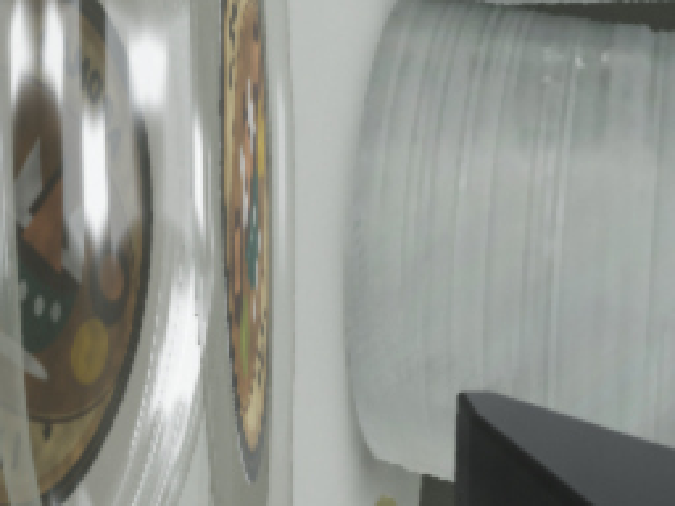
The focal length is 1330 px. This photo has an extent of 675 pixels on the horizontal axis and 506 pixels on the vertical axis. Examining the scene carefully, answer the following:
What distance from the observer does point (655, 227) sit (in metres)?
0.34

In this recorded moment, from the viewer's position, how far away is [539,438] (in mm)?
56

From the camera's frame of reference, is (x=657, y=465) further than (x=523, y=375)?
No

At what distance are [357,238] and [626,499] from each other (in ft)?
1.07

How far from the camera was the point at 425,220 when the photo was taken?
1.179 ft

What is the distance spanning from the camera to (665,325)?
34.3cm

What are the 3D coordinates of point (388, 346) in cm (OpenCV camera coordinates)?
(1.4, 2.6, 36.9)

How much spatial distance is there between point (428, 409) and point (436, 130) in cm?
7.9

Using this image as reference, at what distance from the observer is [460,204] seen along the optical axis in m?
0.36

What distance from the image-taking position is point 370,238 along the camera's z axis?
1.190ft

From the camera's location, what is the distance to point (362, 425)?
395 millimetres

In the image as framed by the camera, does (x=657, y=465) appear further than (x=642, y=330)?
No

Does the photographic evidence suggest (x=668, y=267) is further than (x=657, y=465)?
Yes

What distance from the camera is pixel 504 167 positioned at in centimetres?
35.7

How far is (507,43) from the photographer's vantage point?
0.38m

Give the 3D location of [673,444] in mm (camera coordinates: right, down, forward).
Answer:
(91, 52, 356)

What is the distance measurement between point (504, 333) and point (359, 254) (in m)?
0.04

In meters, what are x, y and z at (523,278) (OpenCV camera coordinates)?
(0.049, 0.007, 0.352)

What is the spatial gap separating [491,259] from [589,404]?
4.7 cm

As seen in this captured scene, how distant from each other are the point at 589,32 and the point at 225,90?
0.943ft
